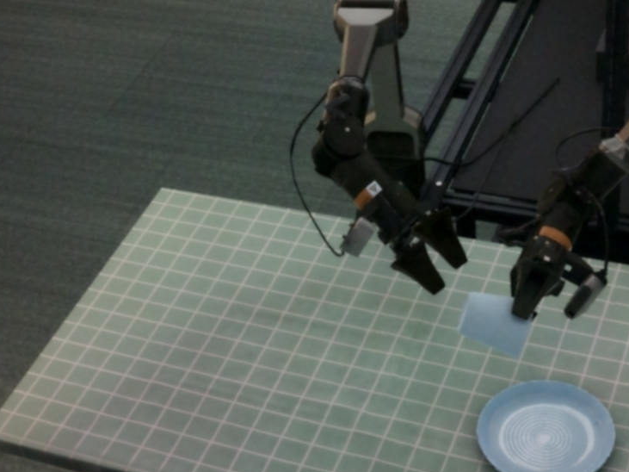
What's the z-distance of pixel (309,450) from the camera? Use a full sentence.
In camera coordinates, pixel (309,450) has a depth of 5.7 ft.

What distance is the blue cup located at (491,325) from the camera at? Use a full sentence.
The picture puts the blue cup located at (491,325) at a depth of 5.1 ft.

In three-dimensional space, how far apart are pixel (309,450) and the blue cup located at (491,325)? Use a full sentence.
The estimated distance from the blue cup located at (491,325) to pixel (309,450) is 1.1 ft.

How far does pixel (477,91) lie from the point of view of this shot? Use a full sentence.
The scene depth at pixel (477,91) is 7.7 ft.

